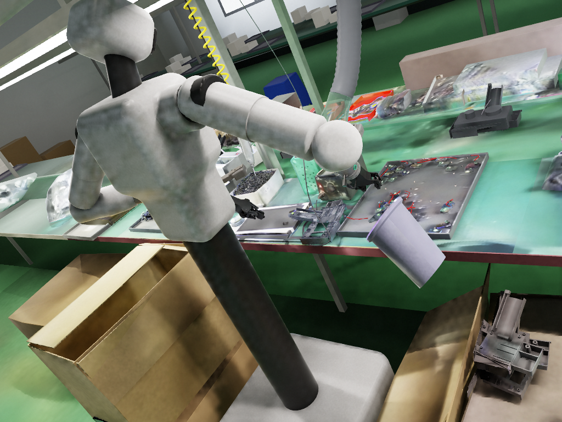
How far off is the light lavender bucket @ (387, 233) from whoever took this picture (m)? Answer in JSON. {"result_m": 1.02}
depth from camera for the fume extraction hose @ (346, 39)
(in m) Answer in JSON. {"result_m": 1.35}
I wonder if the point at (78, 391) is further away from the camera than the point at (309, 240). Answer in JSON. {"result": true}
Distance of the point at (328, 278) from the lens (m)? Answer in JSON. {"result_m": 2.02}
